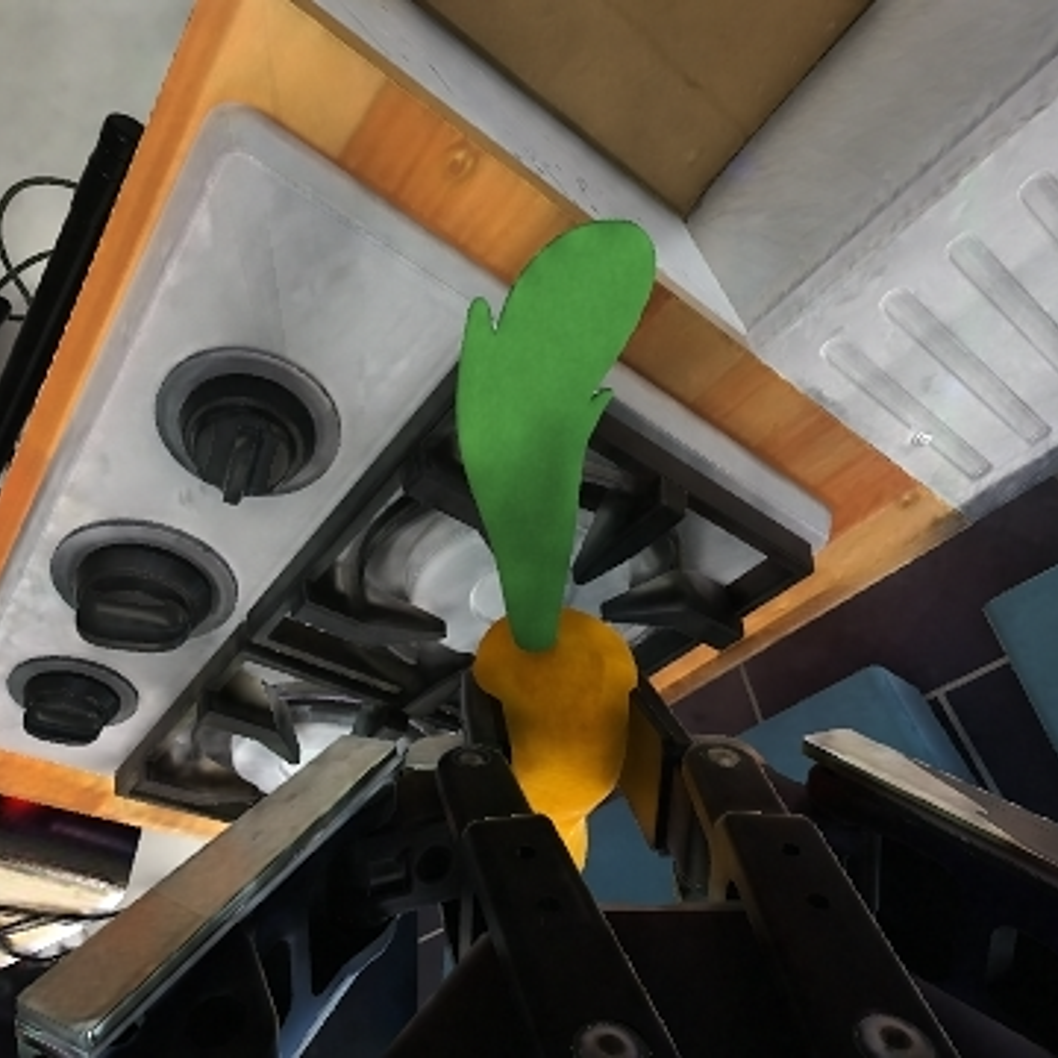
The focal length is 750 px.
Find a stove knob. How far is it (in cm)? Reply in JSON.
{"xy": [157, 598], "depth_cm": 23.4}
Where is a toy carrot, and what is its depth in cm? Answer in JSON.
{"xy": [539, 445], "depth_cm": 13.9}
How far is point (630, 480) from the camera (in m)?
0.218
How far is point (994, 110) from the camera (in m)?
0.182
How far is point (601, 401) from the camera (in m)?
0.139
